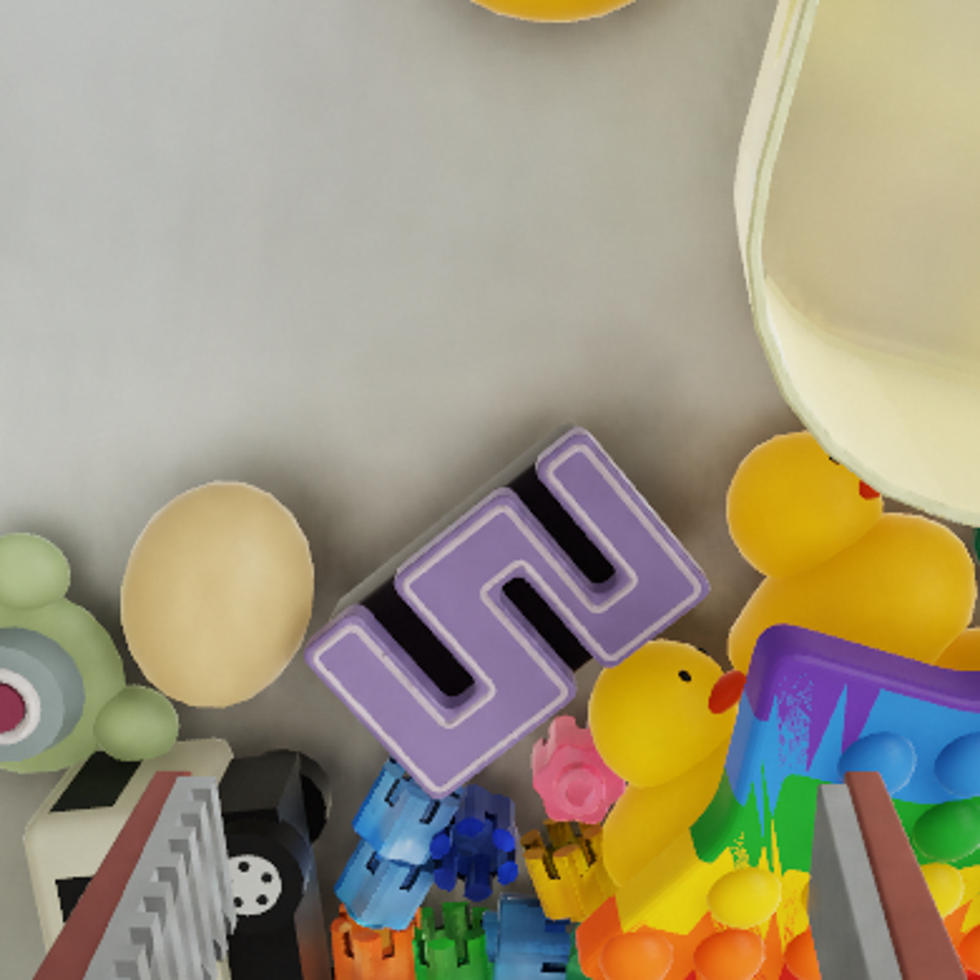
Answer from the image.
Please check if the fingers are aligned to the beige toy egg within 25 mm. Answer yes or no.
No.
How far away is the pale green toy near column 18, row 697 from the hand's fingertips? Measure in millimeters.
Close to 147 mm.
How far ahead along the tool axis is the purple number toy near column 473, row 599 from the TCP? Measure in millimeters.
That'd be 96 mm.
I need to center on the purple number toy near column 473, row 599. Shift left or right?
Should be left.
Distance, please: fingertips to the surface at column 564, row 566. Measure in millimeters.
Something like 100 mm.
By how much should the gripper move forward to bring its tips level with the beige toy egg? Measure in millimeters.
Still 91 mm.
